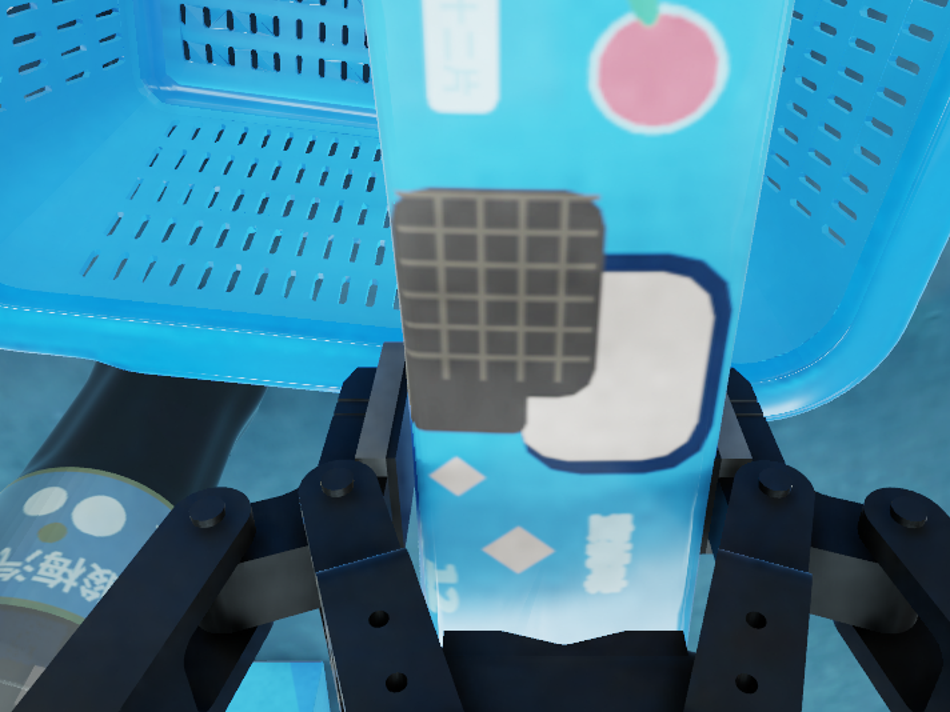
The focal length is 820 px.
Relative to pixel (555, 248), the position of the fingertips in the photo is lower.
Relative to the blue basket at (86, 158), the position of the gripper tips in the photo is lower.
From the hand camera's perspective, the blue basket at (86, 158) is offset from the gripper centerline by 11 mm up.
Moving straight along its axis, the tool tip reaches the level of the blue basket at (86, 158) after 102 mm.
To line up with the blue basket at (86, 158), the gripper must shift left.
